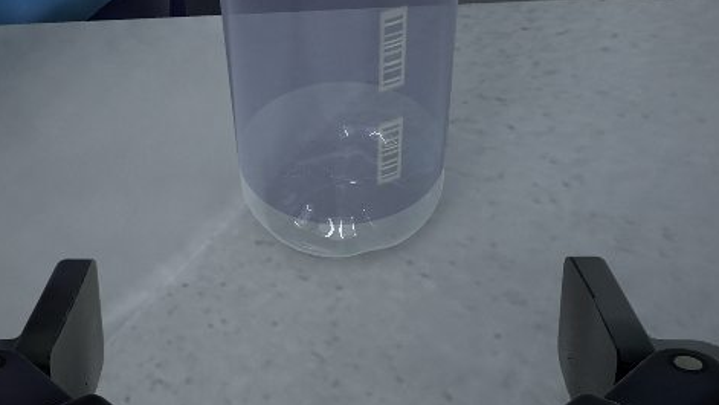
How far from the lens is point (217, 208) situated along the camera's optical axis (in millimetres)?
387

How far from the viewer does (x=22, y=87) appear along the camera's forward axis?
435 mm

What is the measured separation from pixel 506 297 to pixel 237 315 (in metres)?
0.090

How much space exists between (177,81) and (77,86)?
4.1cm

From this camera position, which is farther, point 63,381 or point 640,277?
point 640,277

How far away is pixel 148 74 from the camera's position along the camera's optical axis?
0.441 metres

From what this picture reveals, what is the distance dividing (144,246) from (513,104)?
15.6 cm

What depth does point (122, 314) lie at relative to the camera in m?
0.353

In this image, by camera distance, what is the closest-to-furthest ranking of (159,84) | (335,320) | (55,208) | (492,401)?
(492,401) → (335,320) → (55,208) → (159,84)

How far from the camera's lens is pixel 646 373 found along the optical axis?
151 millimetres

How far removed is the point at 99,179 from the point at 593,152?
7.31 inches

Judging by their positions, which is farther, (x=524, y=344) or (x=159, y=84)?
(x=159, y=84)

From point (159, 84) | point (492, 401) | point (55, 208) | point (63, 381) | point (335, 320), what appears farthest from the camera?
point (159, 84)

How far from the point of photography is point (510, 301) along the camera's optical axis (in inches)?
14.07

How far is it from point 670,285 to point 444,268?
7.5 cm

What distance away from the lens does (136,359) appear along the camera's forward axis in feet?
1.117

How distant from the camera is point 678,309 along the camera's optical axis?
355 mm

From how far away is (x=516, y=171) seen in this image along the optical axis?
40.0 cm

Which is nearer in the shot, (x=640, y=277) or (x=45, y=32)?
(x=640, y=277)

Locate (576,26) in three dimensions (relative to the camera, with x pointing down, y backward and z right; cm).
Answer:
(-7.5, -46.1, 9.2)

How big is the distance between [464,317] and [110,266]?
0.123 metres

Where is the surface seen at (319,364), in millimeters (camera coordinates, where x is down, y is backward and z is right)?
(52, -339, -13)

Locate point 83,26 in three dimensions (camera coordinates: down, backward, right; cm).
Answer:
(-7.7, -46.3, -12.1)
